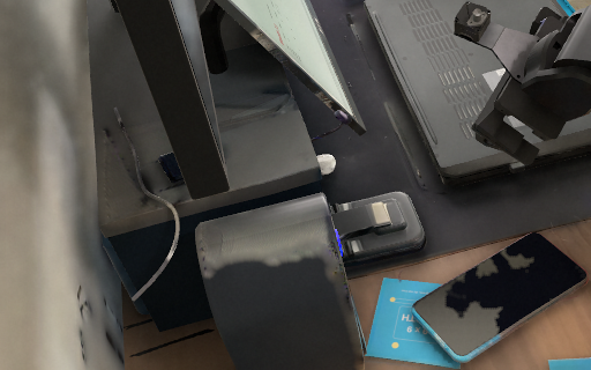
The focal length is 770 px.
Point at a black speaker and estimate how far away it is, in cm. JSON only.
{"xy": [268, 301], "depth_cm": 60.9}
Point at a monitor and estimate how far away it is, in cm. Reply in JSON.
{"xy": [301, 51], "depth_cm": 78.1}
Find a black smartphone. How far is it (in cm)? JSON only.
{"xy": [523, 289], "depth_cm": 74.6}
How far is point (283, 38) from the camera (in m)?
0.749
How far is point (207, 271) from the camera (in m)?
0.611
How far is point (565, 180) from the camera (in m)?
0.843
